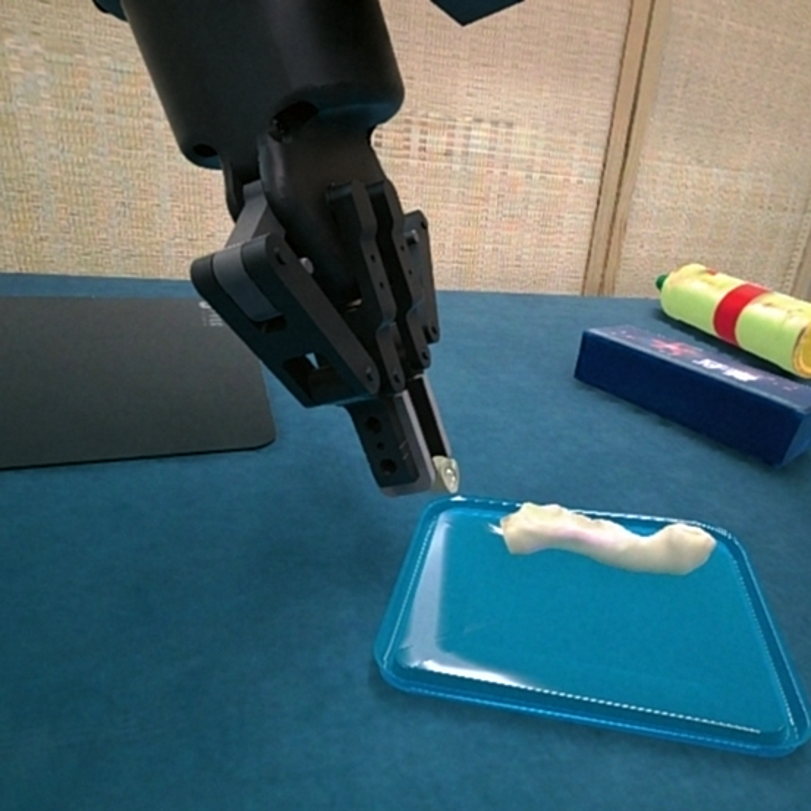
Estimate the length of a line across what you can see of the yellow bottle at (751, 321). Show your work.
Physical span ~ 5.8 cm
Opposite edges: (742, 348), (765, 288)
Apparent span = sqrt((765 - 742)**2 + (348 - 288)**2) = 64 px
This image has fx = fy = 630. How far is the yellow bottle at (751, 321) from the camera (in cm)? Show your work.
Distance from the camera = focal length * physical span / apparent span = 630 * 5.8 / 64 = 57.1 cm
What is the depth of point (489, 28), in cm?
85.0
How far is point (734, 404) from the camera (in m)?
0.381
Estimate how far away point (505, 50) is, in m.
0.867
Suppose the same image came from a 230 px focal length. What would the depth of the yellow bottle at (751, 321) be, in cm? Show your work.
Distance from the camera = focal length * physical span / apparent span = 230 * 5.8 / 64 = 20.8 cm
